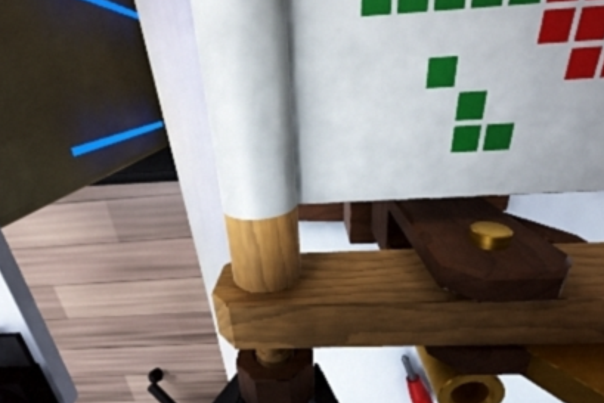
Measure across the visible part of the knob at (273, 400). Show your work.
True span ~ 1.7 cm
Opposite edges: (245, 400), (310, 400)
Span in the image = 310 - 245 = 65 px
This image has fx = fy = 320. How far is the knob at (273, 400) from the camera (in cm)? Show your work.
Distance from the camera = focal length * true span / span in the image = 320 * 1.7 / 65 = 8.4 cm
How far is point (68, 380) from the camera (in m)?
0.334
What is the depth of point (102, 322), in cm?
127.7
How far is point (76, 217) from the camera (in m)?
1.095
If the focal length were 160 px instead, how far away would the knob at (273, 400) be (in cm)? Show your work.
Distance from the camera = focal length * true span / span in the image = 160 * 1.7 / 65 = 4.2 cm
